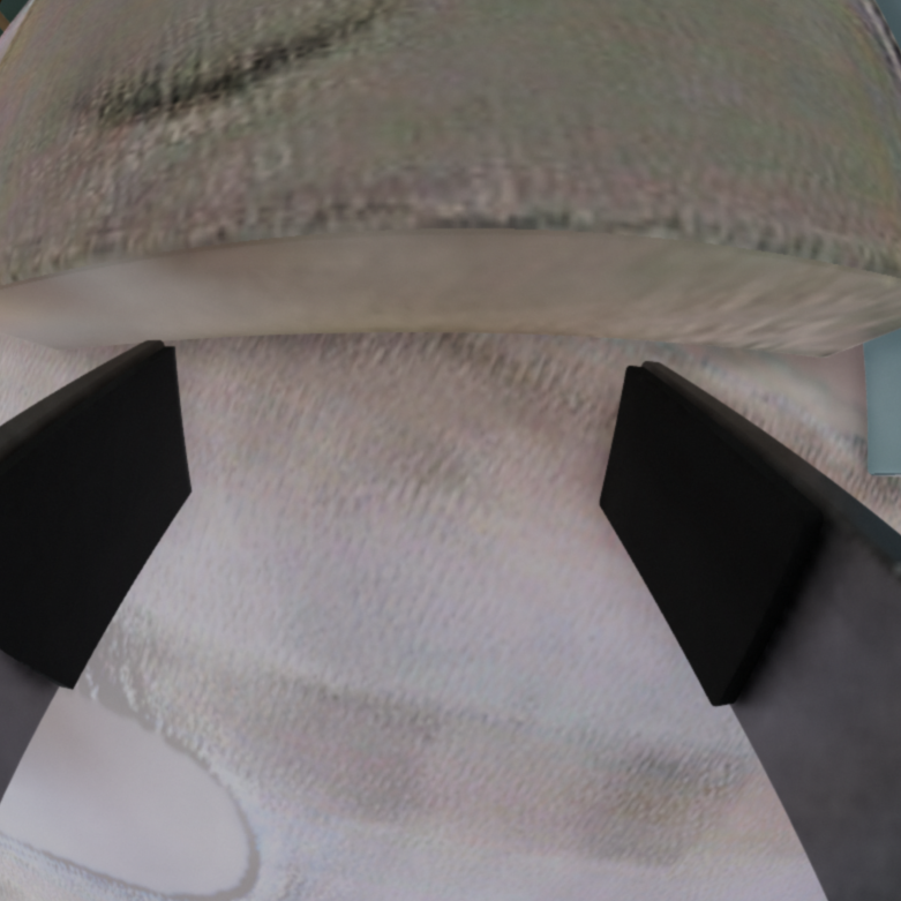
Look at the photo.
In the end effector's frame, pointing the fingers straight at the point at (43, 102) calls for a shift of 7 cm to the left and 7 cm up.
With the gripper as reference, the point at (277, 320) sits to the left.
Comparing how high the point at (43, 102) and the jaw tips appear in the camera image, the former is higher.
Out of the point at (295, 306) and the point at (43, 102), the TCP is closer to the point at (295, 306).
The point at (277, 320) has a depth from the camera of 10 cm.
